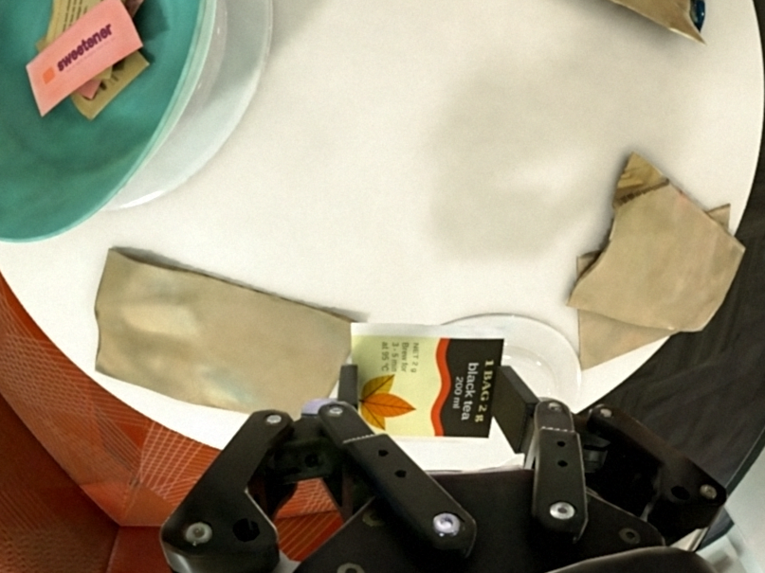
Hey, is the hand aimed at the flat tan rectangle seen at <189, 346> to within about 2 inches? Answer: No
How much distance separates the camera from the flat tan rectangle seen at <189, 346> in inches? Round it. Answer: Approximately 9 inches
